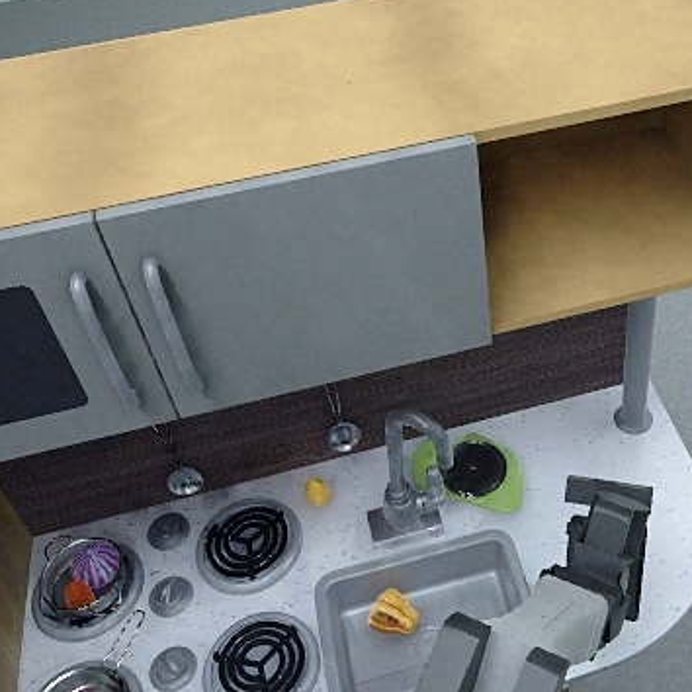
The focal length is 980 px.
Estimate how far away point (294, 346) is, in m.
0.839
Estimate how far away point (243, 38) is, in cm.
88.0
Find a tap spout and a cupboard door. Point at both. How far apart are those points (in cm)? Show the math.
Tap spout: at (442, 454), depth ~ 111.3 cm
Cupboard door: at (216, 311), depth ~ 79.0 cm
Offset in the image plane ~ 24.4 cm
Depth offset = 111.3 - 79.0 = 32.3 cm
Total distance = sqrt(offset in the image plane**2 + depth offset**2) = sqrt(24.4**2 + 32.3**2) = 40.5 cm
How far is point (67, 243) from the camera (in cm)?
71.0
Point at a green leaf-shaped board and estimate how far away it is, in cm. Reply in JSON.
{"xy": [511, 499], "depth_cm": 127.7}
